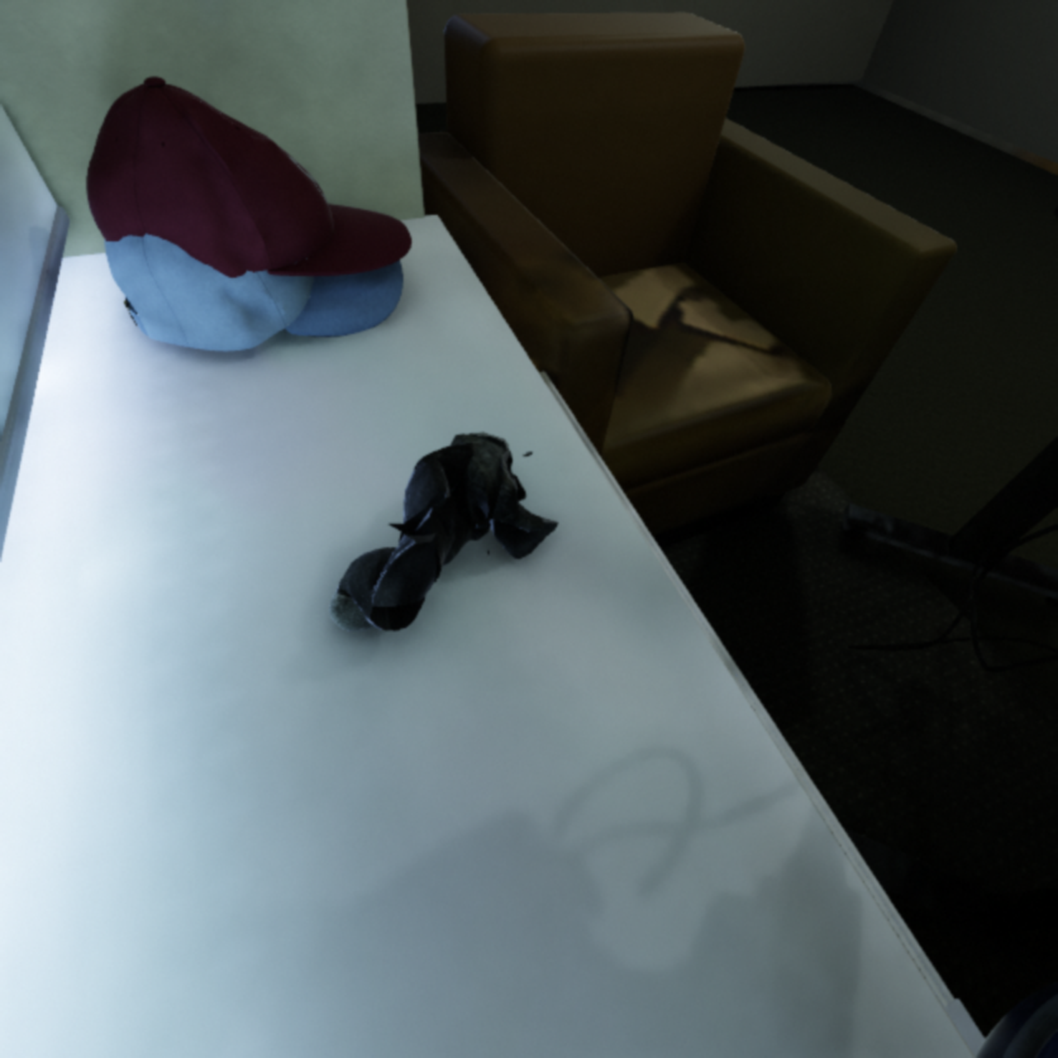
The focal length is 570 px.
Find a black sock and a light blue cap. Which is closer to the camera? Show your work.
Black sock: pixel (470, 491), depth ≈ 36.2 cm
Light blue cap: pixel (214, 309), depth ≈ 47.6 cm
Depths: 36.2 < 47.6
Answer: black sock
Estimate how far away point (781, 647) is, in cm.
122.8
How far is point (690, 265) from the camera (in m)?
1.410
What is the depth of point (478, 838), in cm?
28.4
